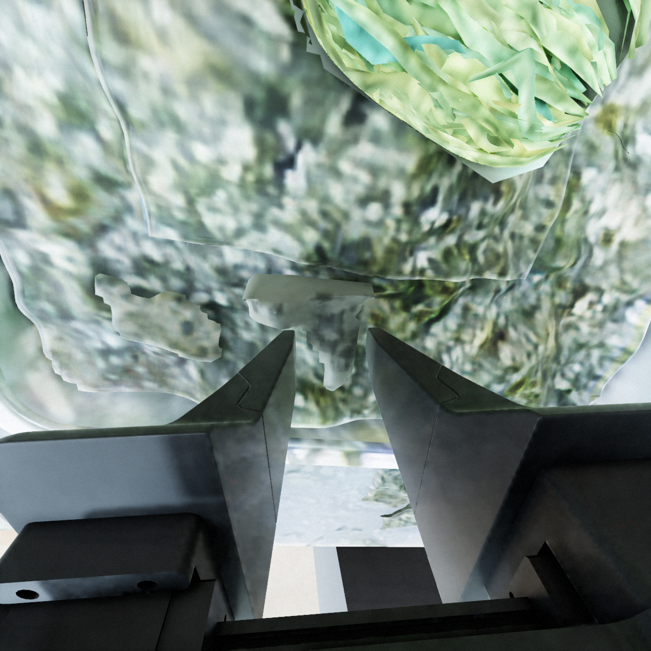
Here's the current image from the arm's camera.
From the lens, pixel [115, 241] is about 10.8 cm away.
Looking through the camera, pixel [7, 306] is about 11.1 cm away.
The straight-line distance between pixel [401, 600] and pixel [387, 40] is 42.7 cm.
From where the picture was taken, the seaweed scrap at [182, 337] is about 10.7 cm away.
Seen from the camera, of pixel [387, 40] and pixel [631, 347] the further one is pixel [631, 347].
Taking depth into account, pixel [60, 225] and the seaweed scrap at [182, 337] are 5.0 cm apart.
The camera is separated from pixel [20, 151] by 8.6 cm.
